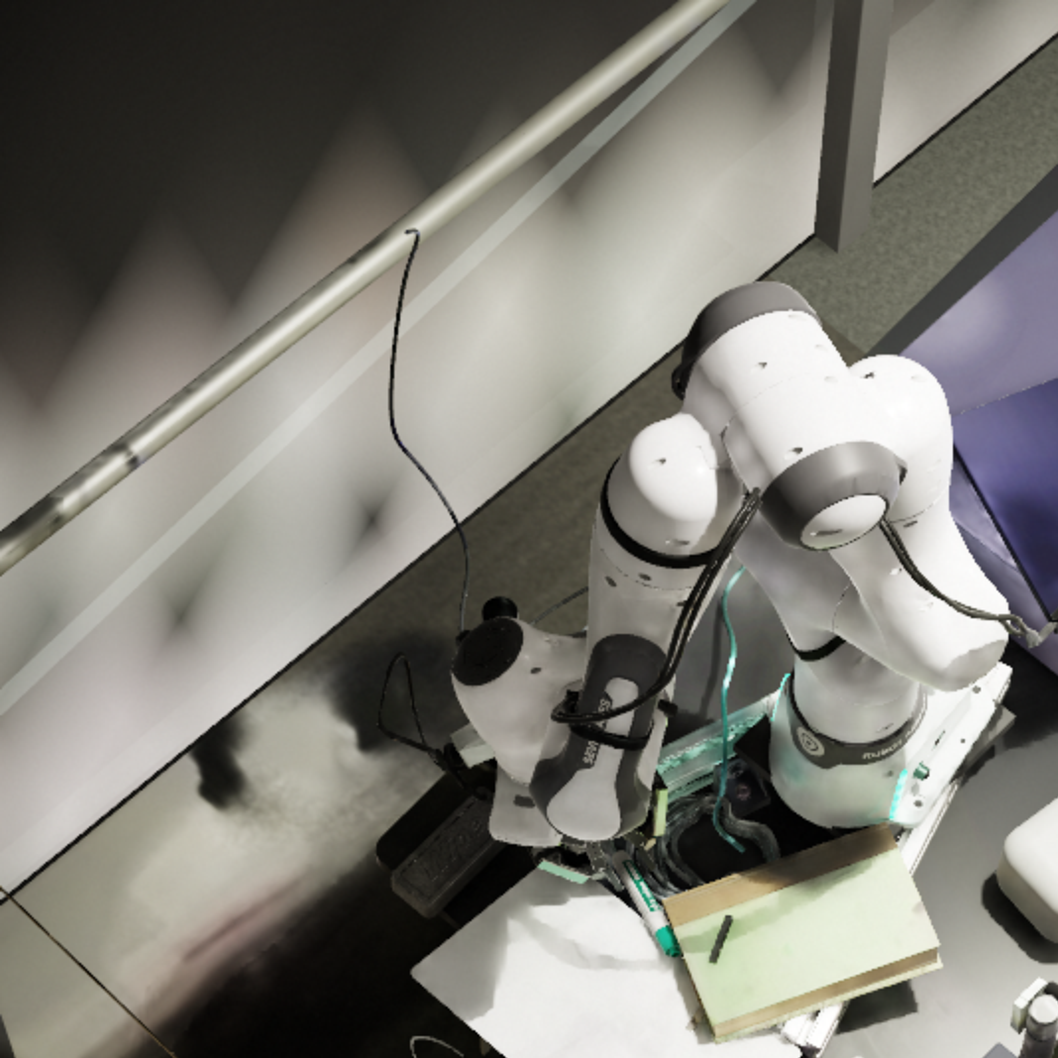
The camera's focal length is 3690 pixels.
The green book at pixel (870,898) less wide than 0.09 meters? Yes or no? no
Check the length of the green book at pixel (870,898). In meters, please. 0.22 meters
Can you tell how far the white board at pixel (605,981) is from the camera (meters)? 3.30 meters
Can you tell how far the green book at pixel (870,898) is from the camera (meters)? 3.30 meters
